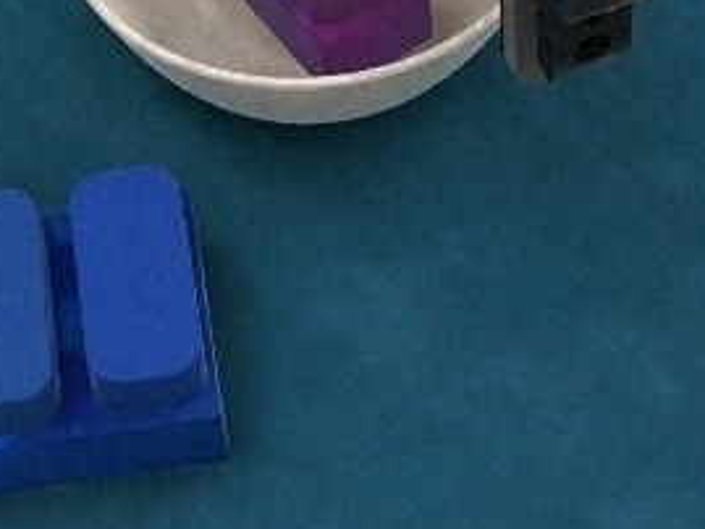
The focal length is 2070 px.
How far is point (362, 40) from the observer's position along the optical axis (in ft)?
1.606

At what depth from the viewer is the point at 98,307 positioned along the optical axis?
1.459 feet

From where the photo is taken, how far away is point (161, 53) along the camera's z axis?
462mm

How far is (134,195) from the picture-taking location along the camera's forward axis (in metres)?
0.461

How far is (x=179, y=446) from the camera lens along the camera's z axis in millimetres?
455

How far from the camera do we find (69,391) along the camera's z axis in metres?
0.450
